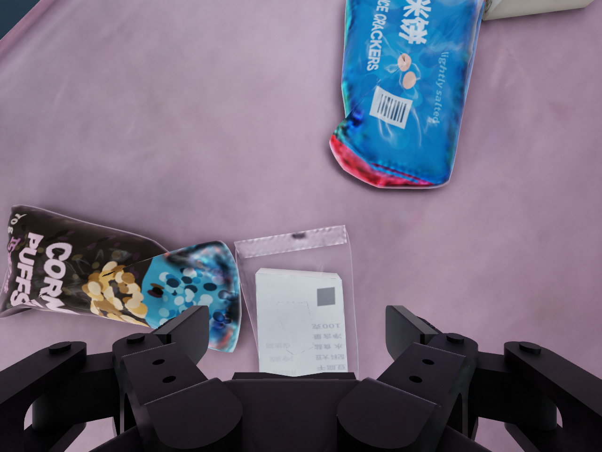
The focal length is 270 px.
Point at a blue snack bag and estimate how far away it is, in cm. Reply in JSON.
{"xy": [431, 52], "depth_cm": 19.9}
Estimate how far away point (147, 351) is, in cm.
6.6
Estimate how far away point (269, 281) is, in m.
0.210
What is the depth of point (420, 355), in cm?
6.4
